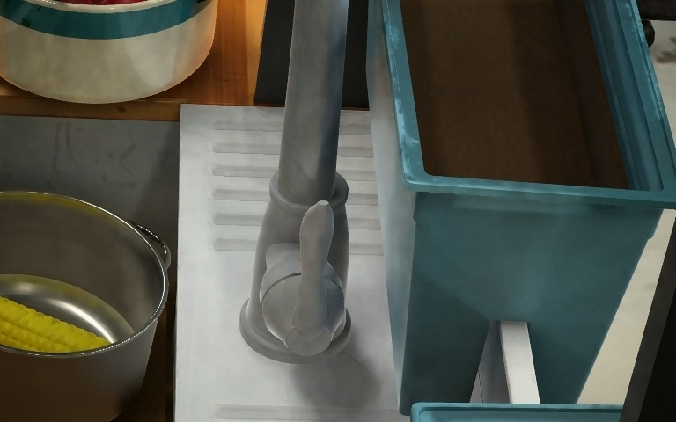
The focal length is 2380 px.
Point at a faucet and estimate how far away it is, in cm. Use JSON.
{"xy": [305, 285], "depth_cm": 93.0}
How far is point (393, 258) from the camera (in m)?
0.935
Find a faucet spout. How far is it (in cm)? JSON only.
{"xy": [312, 109], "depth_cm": 93.5}
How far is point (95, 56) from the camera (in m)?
1.107
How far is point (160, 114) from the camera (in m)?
1.148
